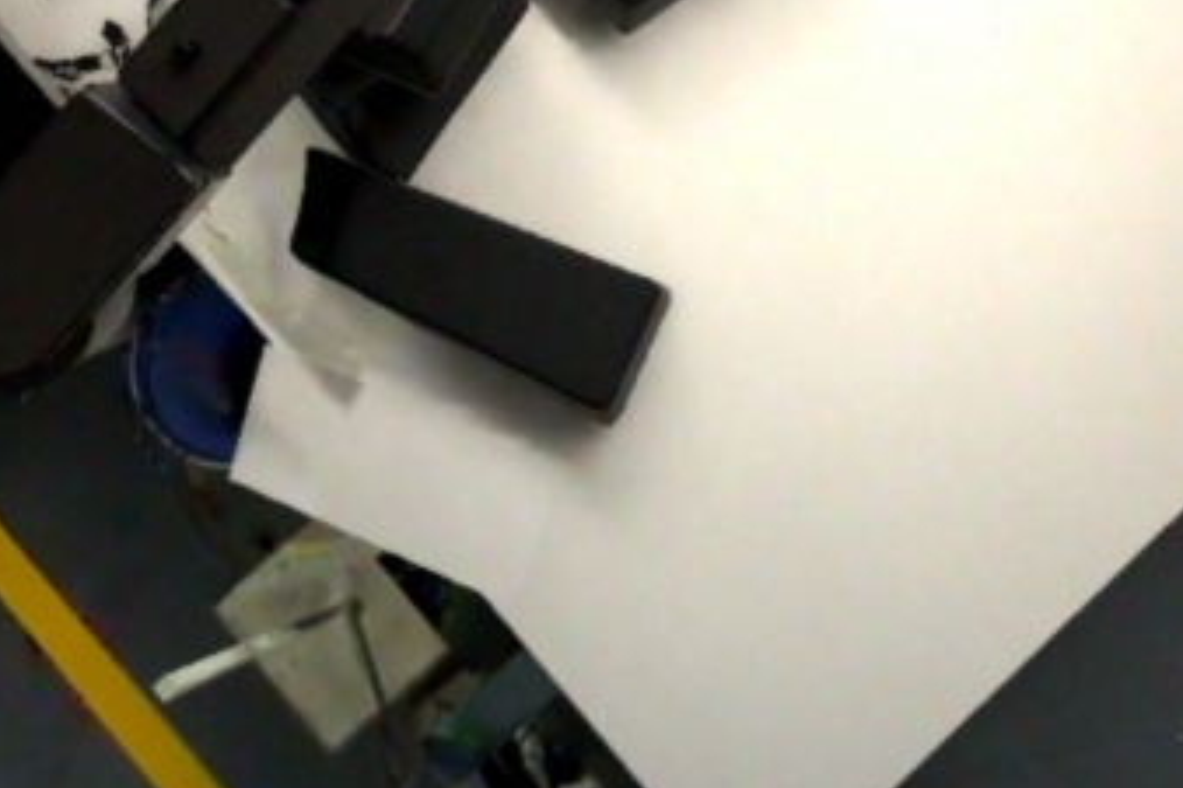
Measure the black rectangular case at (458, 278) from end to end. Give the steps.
Real size ≈ 32.8 cm
Edge pixels: (297, 209), (646, 360)
Size in the image = sqrt((646 - 297)^2 + (360 - 209)^2) = 380 px
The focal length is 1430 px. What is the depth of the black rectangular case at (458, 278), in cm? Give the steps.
Distance = focal length * real size / size in the image = 1430 * 32.8 / 380 = 123.4 cm
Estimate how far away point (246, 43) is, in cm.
80.1
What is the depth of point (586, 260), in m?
1.229
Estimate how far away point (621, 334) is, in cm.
121.9
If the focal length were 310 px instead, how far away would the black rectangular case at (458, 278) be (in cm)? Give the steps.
Distance = focal length * real size / size in the image = 310 * 32.8 / 380 = 26.8 cm
